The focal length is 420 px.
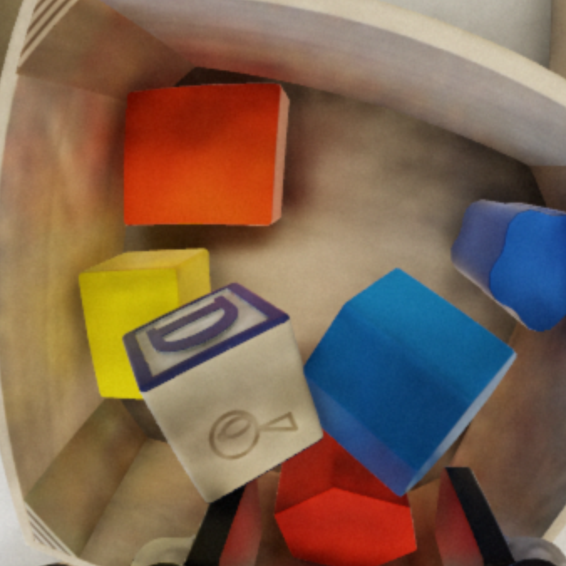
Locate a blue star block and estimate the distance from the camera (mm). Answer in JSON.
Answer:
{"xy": [546, 277], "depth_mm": 80}

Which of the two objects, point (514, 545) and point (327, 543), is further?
point (327, 543)

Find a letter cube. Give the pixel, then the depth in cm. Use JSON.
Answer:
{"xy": [240, 426], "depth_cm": 7.5}

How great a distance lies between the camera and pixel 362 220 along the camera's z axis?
0.378 feet

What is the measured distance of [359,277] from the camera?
0.390ft

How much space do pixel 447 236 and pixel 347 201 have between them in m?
0.03

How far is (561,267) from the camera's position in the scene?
3.12 inches

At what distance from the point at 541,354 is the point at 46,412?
0.13m

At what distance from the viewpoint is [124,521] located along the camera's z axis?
102mm

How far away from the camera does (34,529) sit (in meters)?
0.09

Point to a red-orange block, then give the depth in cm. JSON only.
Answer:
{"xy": [210, 163], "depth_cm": 9.8}

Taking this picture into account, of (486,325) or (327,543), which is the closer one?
(327,543)

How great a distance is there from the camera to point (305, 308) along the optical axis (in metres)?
0.12

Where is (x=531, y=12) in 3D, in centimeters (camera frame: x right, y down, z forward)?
(6.9, -8.7, 9.6)

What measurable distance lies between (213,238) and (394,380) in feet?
0.23

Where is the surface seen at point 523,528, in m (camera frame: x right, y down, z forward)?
(0.057, 0.057, 0.077)

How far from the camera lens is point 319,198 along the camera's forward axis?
0.12 m

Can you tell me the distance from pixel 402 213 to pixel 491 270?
0.04m

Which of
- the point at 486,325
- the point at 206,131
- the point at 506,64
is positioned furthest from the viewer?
the point at 486,325

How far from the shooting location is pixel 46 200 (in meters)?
0.08
